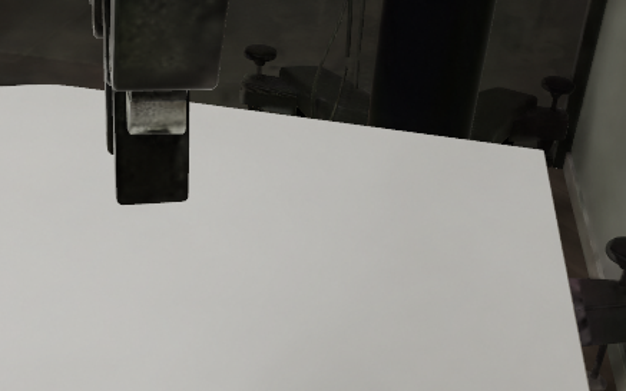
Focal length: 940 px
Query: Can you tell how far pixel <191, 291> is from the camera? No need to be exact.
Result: 63 centimeters
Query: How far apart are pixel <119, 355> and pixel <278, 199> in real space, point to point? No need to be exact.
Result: 23 centimeters
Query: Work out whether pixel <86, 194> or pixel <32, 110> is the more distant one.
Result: pixel <32, 110>
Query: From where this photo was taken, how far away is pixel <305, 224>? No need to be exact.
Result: 72 centimeters
